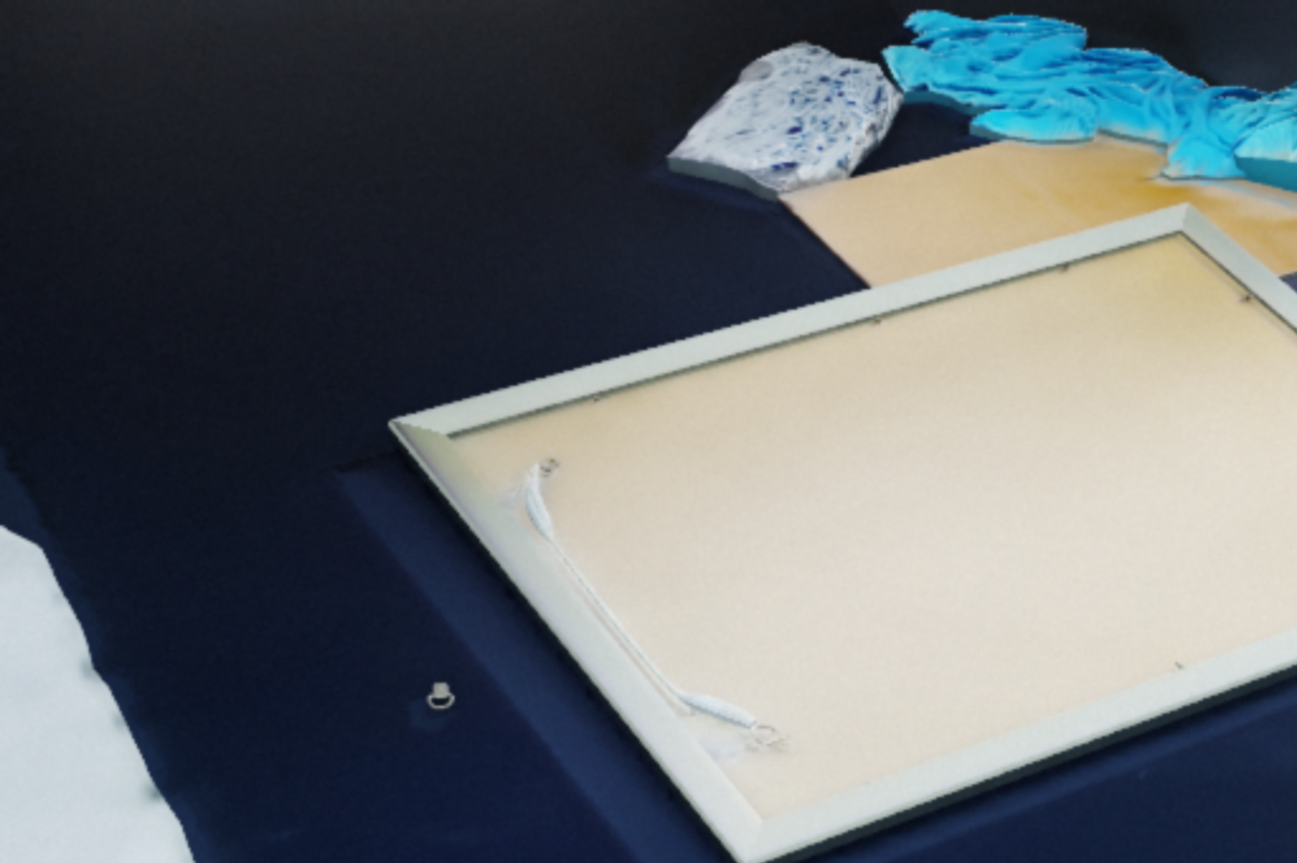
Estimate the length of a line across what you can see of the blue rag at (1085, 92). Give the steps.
True size ~ 25.1 cm
Endpoints: (885, 48), (1228, 125)
Size in the image = sqrt((1228 - 885)**2 + (125 - 48)**2) = 352 px
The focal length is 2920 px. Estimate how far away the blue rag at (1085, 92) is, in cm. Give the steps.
Distance from the camera = focal length * true size / size in the image = 2920 * 25.1 / 352 = 208.2 cm
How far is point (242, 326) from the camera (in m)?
1.76
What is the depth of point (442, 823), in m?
1.44
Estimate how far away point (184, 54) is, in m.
2.01
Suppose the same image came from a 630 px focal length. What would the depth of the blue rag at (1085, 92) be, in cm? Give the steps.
Distance from the camera = focal length * true size / size in the image = 630 * 25.1 / 352 = 44.9 cm
